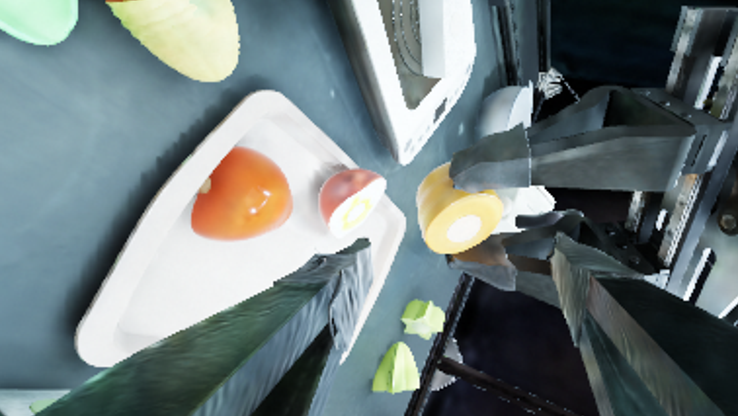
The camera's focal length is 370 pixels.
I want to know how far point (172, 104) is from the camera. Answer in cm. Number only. 20.2
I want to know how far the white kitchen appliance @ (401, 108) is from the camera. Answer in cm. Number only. 28.2
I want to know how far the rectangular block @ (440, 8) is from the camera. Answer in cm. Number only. 25.0
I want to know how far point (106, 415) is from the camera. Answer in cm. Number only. 6.1
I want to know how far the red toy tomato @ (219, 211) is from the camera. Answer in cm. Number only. 21.3
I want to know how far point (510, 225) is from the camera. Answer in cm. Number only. 36.7
